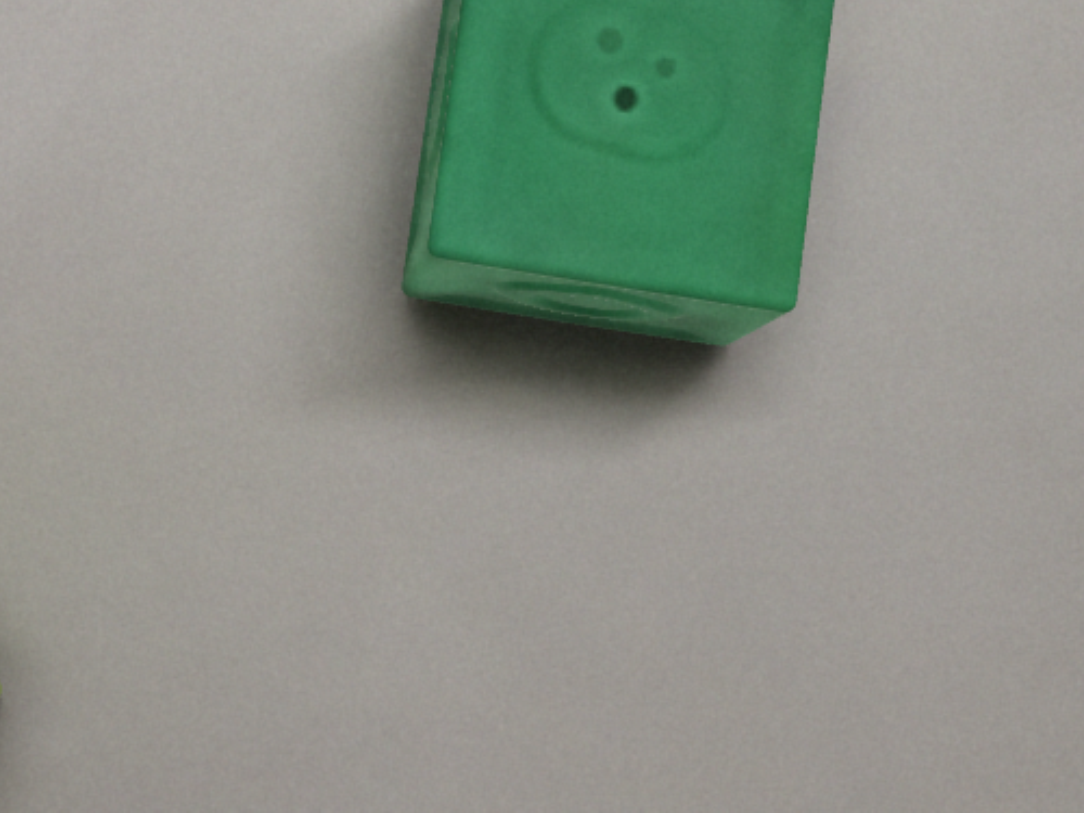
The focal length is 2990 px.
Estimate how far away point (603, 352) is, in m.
0.48
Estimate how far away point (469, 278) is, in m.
0.45
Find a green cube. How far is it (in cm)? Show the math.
Position in the image: (673, 83)
Edge pixels: (429, 89), (814, 146)
Size in pixels = sqrt((814 - 429)^2 + (146 - 89)^2) = 389 px
Physical size: about 5.9 cm
Distance = focal length * physical size / size in pixels = 2990 * 5.9 / 389 = 45.3 cm
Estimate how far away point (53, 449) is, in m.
0.46
